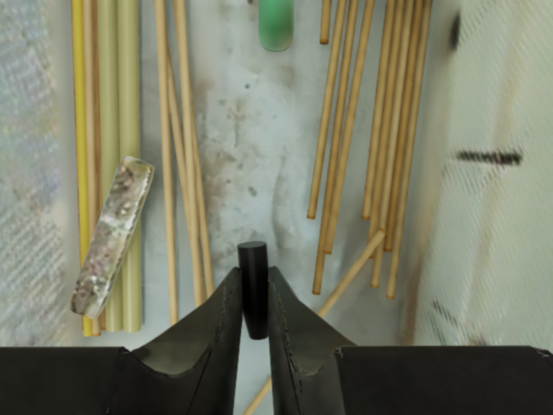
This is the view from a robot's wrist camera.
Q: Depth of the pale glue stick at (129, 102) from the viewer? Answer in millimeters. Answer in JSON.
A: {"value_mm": 152}
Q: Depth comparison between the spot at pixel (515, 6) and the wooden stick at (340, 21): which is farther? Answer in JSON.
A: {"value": "wooden stick at (340, 21)"}
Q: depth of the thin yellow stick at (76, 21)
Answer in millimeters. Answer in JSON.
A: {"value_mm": 149}
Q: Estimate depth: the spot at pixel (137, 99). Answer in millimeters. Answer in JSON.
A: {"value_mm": 155}
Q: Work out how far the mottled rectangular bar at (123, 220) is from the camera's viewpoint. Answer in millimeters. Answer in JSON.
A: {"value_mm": 149}
